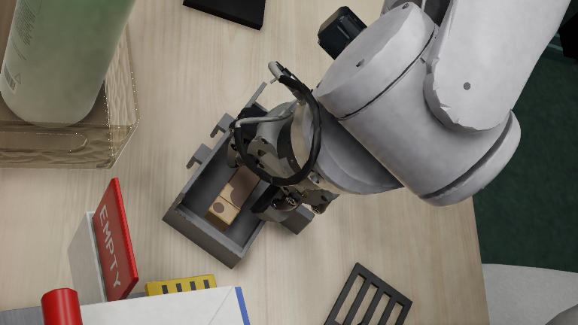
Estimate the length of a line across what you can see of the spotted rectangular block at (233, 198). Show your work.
Physical size ~ 2.2 cm
Edges: (222, 190), (243, 205)
Size in pixels = sqrt((243 - 222)**2 + (205 - 190)**2) = 26 px
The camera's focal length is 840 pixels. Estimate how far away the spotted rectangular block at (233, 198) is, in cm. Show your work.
Depth = focal length * physical size / size in pixels = 840 * 2.2 / 26 = 71.1 cm
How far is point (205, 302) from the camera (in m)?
0.424
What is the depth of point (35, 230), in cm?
64.0
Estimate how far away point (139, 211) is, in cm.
68.3
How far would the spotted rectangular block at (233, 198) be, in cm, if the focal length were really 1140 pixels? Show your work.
Depth = focal length * physical size / size in pixels = 1140 * 2.2 / 26 = 96.5 cm
